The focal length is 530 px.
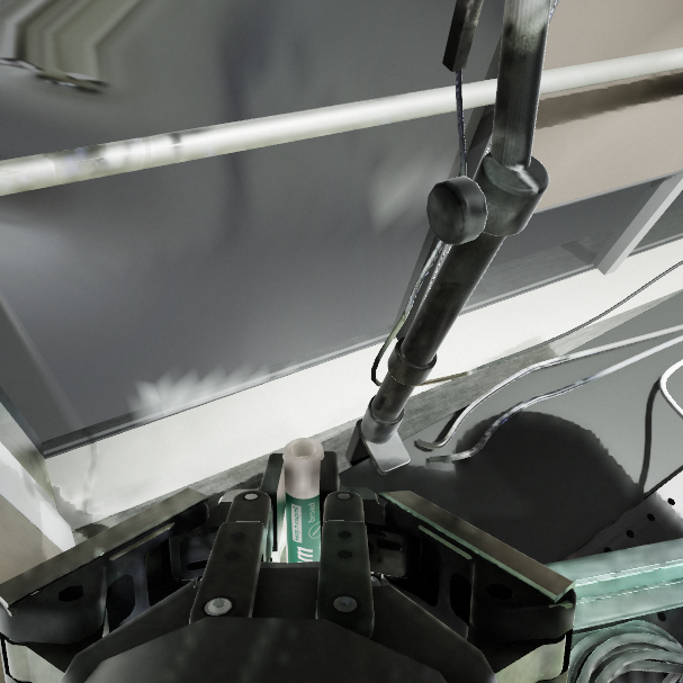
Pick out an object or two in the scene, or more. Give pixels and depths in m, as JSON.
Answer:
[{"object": "cable coil", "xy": [607, 662], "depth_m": 0.333}]

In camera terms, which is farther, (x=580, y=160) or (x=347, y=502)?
(x=580, y=160)

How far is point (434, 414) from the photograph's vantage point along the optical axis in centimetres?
160.6

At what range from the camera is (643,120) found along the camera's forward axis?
140.0 cm

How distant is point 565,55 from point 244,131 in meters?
0.724

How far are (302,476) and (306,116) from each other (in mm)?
691

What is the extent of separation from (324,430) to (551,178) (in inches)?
35.83

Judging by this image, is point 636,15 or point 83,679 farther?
point 636,15

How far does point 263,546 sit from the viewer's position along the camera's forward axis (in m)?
0.137

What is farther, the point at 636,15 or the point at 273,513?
the point at 636,15

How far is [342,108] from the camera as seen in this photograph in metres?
0.798

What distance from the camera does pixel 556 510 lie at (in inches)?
16.16

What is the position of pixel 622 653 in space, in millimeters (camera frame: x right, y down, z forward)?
(182, 202, 337)

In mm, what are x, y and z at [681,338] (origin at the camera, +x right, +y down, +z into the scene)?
(329, -2, 521)

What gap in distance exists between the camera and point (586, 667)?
0.323 meters

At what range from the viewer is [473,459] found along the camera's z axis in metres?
0.426

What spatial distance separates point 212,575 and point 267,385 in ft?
4.842

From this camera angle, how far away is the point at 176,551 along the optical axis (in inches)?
5.95
